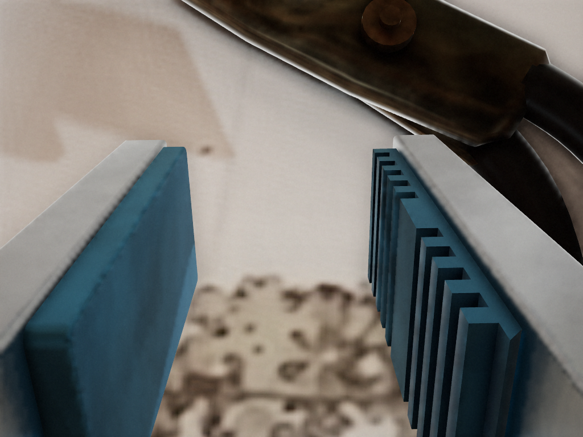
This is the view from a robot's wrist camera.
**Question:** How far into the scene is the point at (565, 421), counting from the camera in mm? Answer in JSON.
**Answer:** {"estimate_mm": 31}

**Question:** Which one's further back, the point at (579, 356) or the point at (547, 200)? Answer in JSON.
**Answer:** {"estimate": "point at (547, 200)"}

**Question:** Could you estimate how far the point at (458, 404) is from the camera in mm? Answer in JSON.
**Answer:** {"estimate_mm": 40}

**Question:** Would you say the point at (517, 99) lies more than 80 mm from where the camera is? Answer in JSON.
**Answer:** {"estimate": true}

